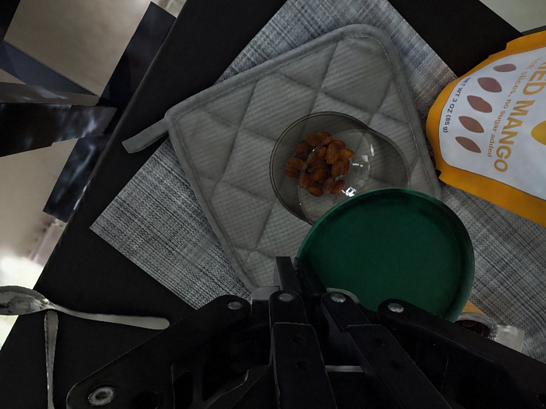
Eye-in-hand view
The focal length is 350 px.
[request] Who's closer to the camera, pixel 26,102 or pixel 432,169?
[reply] pixel 432,169
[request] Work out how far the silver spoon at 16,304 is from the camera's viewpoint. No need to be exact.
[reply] 13 inches
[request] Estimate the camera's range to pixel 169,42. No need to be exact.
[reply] 11 inches
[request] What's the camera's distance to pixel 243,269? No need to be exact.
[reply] 13 inches
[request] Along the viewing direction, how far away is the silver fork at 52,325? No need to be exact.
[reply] 13 inches
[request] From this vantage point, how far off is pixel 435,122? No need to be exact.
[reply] 12 inches
